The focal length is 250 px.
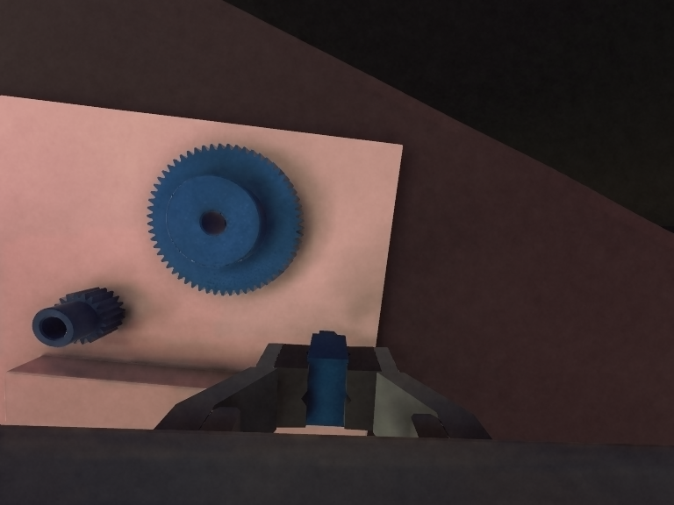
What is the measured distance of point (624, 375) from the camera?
130 mm

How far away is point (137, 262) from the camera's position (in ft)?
0.368

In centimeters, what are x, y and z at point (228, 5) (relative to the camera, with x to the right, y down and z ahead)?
(-4.7, -10.7, 10.9)

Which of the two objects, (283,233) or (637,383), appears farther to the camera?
(637,383)

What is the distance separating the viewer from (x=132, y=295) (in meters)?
0.114

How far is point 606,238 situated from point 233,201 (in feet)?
0.568

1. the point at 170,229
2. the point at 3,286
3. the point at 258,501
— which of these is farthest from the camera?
the point at 3,286

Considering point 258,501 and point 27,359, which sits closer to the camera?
point 258,501

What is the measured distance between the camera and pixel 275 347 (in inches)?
3.12

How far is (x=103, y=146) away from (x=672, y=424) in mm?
312

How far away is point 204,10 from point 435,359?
19.4 centimetres

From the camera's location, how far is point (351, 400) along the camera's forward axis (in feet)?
0.229

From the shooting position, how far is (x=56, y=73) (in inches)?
4.33

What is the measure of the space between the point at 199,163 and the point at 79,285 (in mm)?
81

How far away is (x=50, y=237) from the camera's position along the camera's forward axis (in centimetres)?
11.0

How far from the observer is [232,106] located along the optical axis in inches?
4.45

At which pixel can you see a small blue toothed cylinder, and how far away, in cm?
(68, 326), 9.4 cm

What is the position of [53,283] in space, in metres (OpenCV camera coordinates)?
(-0.127, 0.014, 0.112)
